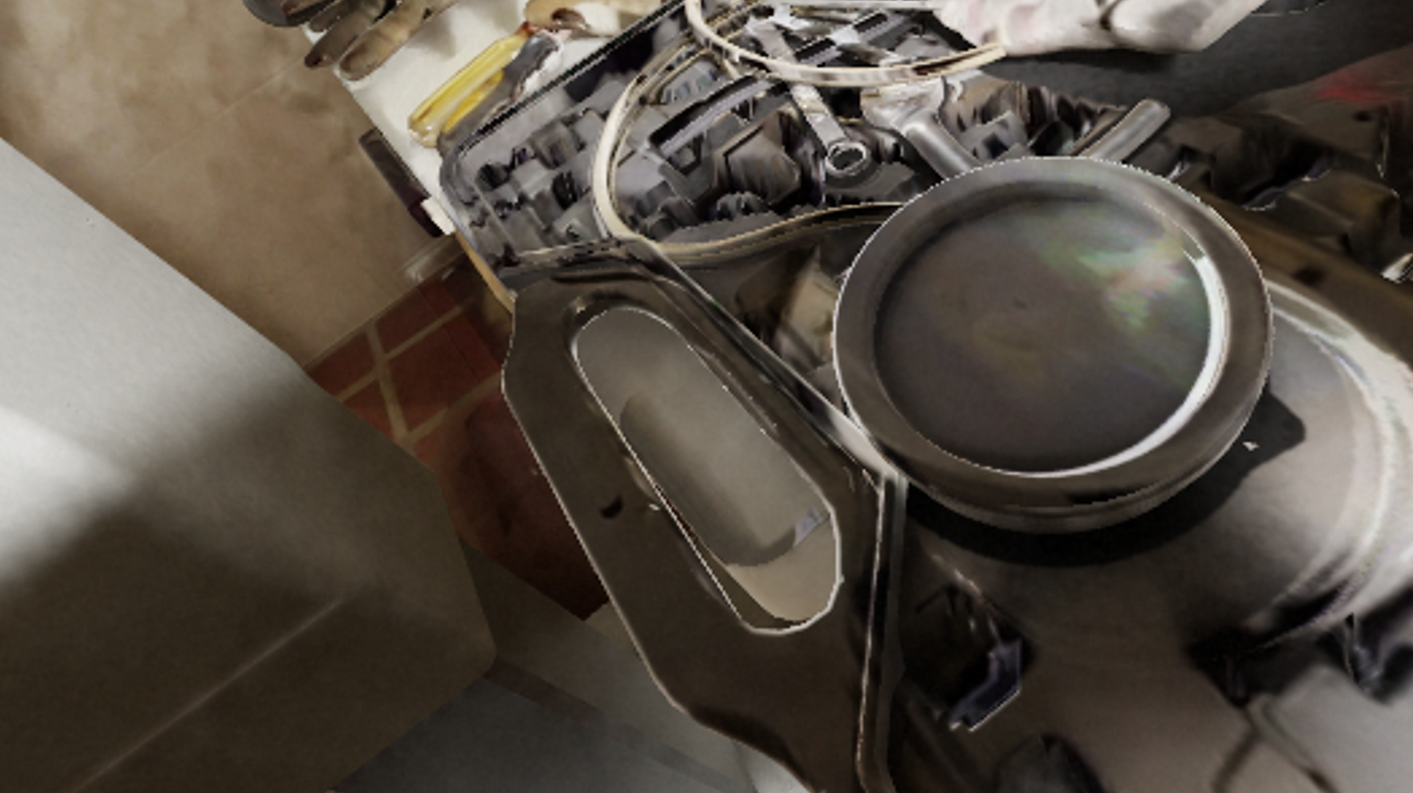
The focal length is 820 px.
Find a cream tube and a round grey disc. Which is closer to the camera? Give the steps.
Cream tube: pixel (694, 14), depth ≈ 37.2 cm
Round grey disc: pixel (961, 341), depth ≈ 21.2 cm
Depths: 21.2 < 37.2
Closer to the camera: round grey disc
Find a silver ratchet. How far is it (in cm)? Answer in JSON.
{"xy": [893, 111], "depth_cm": 30.8}
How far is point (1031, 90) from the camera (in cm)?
30.5
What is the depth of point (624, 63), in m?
0.405
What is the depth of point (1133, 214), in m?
0.216
